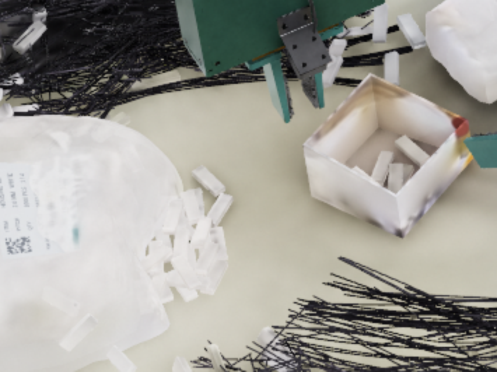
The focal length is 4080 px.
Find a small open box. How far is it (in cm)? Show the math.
Position in the image: (364, 133)
Edge pixels: (320, 124), (447, 185)
Size in the image = sqrt((447 - 320)^2 + (185 - 124)^2) = 141 px
Physical size ≈ 11.0 cm
Depth = focal length * physical size / size in the image = 4080 * 11.0 / 141 = 318.3 cm
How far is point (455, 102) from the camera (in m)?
3.23
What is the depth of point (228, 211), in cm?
317.1
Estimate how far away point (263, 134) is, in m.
3.23
